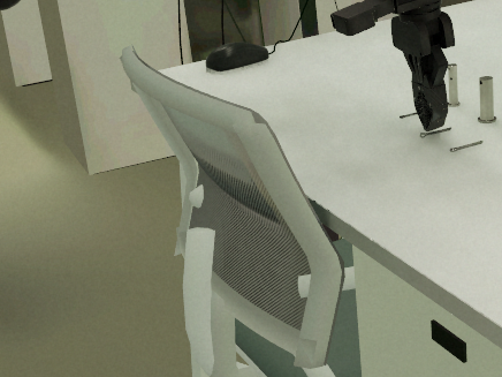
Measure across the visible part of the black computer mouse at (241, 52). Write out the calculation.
Actual size ≈ 11.5 cm
Edge pixels: (204, 62), (265, 47)
Apparent size = √((265 - 204)² + (62 - 47)²) = 63 px
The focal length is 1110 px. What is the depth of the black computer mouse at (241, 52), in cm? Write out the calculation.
Distance = focal length · actual size / apparent size = 1110 · 11.5 / 63 = 202.6 cm
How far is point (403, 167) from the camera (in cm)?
147.6
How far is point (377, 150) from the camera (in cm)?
154.4
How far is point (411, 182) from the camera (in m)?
1.43
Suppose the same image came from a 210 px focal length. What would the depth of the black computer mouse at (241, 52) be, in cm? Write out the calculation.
Distance = focal length · actual size / apparent size = 210 · 11.5 / 63 = 38.3 cm
